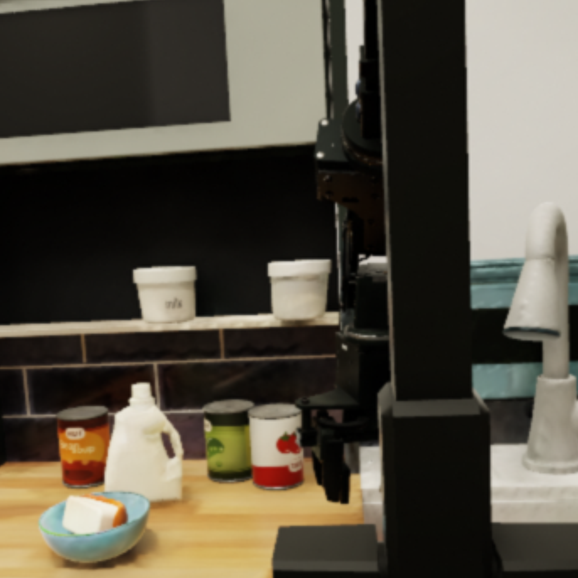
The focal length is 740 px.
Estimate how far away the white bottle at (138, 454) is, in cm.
57.8
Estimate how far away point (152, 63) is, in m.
0.60
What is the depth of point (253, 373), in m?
0.67
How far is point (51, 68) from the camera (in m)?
0.61
